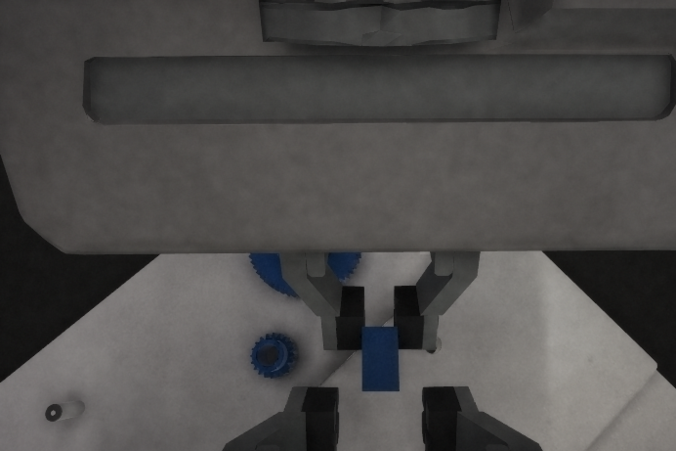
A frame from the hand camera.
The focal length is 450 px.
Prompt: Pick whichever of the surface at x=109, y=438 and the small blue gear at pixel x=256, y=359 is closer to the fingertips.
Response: small blue gear at pixel x=256, y=359

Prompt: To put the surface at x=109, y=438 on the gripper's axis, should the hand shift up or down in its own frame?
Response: down

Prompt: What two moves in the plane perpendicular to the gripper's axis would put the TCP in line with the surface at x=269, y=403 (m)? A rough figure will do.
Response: left by 0.06, down by 0.04

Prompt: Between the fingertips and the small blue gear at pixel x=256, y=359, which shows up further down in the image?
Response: the fingertips

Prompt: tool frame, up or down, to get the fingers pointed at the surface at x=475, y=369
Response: down

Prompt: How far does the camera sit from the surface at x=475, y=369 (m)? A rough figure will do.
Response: 0.22

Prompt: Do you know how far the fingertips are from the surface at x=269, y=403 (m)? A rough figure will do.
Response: 0.10

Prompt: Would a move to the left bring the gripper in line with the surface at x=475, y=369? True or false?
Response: false

